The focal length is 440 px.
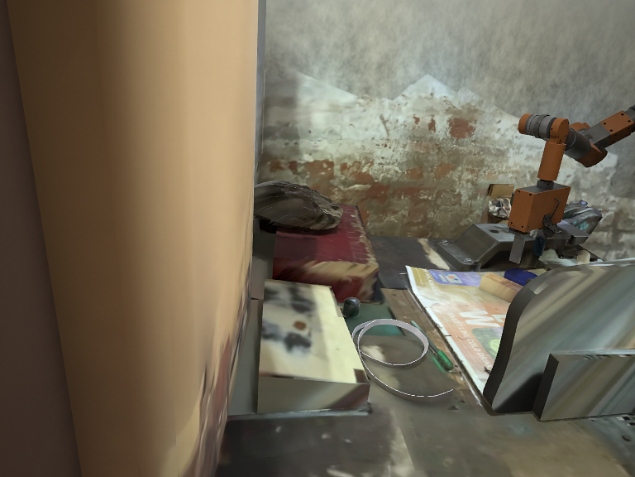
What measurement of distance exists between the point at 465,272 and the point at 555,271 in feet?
1.693

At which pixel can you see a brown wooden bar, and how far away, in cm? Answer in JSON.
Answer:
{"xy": [491, 286], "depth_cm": 100.5}

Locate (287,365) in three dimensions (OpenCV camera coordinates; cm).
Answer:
(-4.3, 18.1, 63.5)

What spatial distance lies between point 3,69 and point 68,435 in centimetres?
25.7

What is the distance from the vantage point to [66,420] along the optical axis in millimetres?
330

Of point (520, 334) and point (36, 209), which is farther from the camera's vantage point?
point (520, 334)

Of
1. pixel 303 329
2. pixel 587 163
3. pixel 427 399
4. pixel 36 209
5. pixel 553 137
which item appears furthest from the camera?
pixel 587 163

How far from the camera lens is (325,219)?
991 mm

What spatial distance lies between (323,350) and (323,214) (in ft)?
1.249

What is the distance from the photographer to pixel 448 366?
0.740m

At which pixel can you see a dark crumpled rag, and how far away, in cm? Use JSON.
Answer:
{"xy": [285, 209], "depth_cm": 98.4}

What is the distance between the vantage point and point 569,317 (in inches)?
23.94

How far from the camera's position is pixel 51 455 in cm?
30.4

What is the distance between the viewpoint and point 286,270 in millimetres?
896

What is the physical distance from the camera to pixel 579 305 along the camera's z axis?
60.3 cm

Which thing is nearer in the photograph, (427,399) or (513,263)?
(427,399)

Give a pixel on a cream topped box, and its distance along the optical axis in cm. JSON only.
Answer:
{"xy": [301, 363], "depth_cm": 64.8}

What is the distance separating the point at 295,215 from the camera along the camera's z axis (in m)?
0.973

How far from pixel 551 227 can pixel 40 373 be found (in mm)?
1006

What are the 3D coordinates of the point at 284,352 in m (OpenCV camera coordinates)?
(-0.050, 0.169, 0.663)

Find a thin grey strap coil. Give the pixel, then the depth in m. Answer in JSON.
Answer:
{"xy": [433, 399], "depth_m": 0.659}
